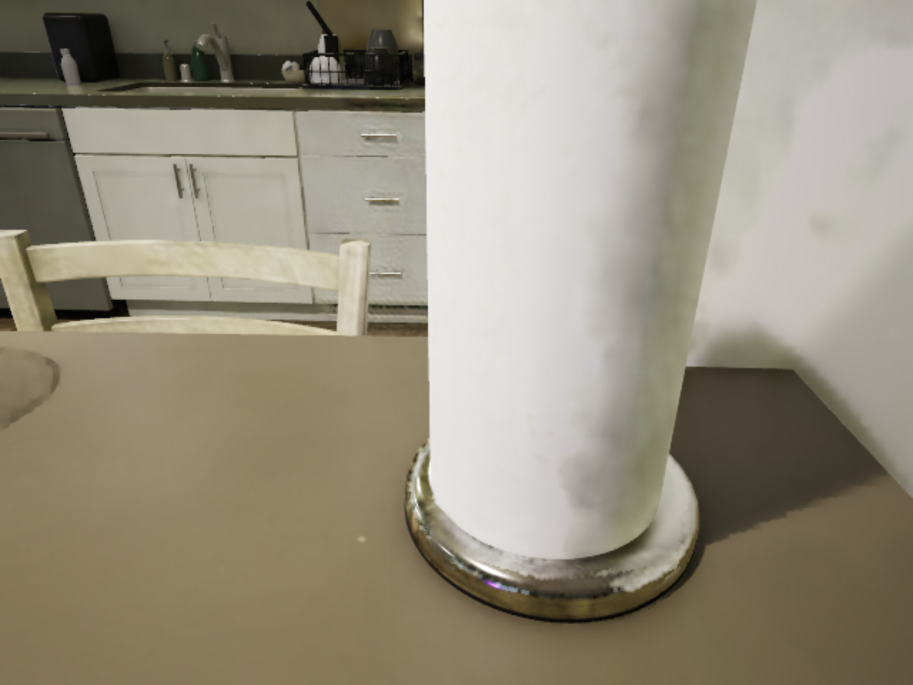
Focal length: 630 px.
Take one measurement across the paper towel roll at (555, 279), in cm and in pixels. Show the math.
Actual size ≈ 12.5 cm
Endpoints: (427, 279), (701, 279)
Size in pixels = 701 - 427 = 274 px
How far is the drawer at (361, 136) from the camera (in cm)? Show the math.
Actual size ≈ 15.3 cm
Endpoints: (361, 111), (361, 155)
Size in pixels = 155 - 111 = 44 px
Distance = focal length * actual size / size in pixels = 630 * 15.3 / 44 = 219.1 cm
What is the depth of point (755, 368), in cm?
56.1
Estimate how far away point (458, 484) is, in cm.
33.7
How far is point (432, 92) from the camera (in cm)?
26.8
